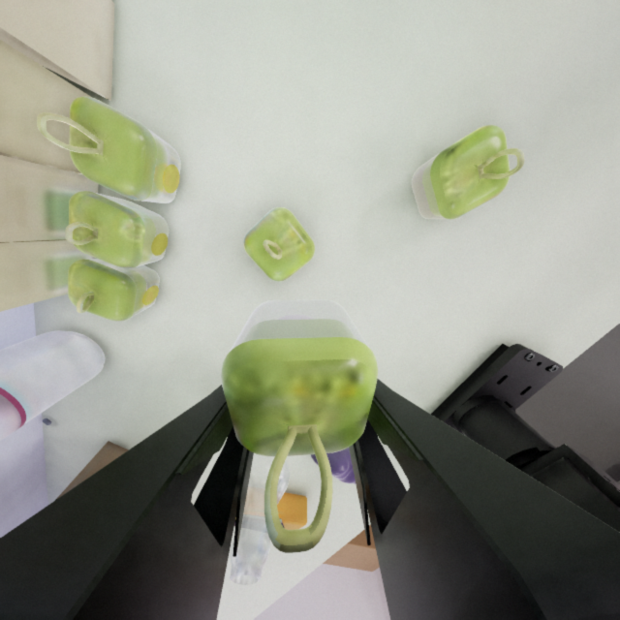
Question: What's the depth to the spot at pixel x=38, y=147 (cm)? Use a full sentence.
Answer: The z-distance from the camera to the spot at pixel x=38, y=147 is 11.9 cm.

Question: What depth would a depth sensor at the camera report for the green case at x=324, y=410 (cm)? Use a full sentence.
Answer: The camera is separated from the green case at x=324, y=410 by 5.0 cm.

Question: Could you work out the distance between the spot at pixel x=366, y=252 and the green case at x=324, y=410 (cm)? Use a full sentence.
Answer: The real-world distance between the spot at pixel x=366, y=252 and the green case at x=324, y=410 is approximately 16.5 cm.

Question: Find the distance between the tall water bottle at x=28, y=393 and the camera. (Unit: cm) Use a full sentence.
Answer: The z-distance from the camera to the tall water bottle at x=28, y=393 is 15.5 cm.

